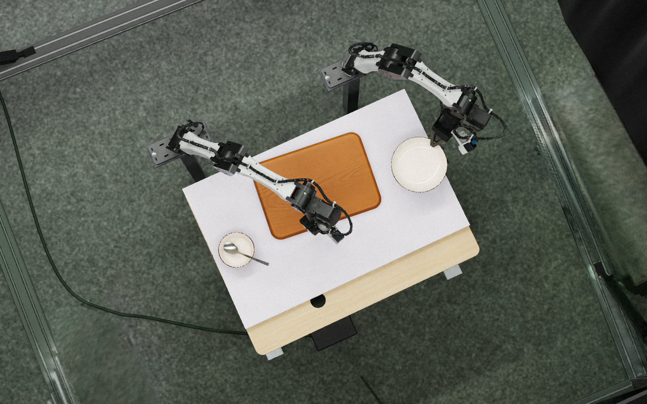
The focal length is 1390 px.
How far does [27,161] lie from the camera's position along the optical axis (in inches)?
204.49

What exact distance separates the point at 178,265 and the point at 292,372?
0.581m

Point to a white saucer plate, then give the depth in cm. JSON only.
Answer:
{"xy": [421, 157], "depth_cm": 443.7}

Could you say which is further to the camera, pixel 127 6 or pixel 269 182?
pixel 127 6

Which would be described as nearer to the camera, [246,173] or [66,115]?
[246,173]

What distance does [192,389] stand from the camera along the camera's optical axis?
16.636 ft

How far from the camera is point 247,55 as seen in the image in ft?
17.202

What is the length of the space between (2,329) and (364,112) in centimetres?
162.1

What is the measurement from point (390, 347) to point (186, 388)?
30.11 inches

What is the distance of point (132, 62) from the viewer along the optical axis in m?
5.243

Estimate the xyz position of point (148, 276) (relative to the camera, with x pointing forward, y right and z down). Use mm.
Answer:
(5130, -648, 278)

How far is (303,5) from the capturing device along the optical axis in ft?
17.284

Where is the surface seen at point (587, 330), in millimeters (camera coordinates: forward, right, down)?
(5087, 968, 470)

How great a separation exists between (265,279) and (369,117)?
0.627m

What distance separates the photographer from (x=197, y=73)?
17.175 feet

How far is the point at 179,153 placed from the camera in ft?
14.450

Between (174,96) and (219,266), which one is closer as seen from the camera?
(219,266)

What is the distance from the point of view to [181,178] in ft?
16.995
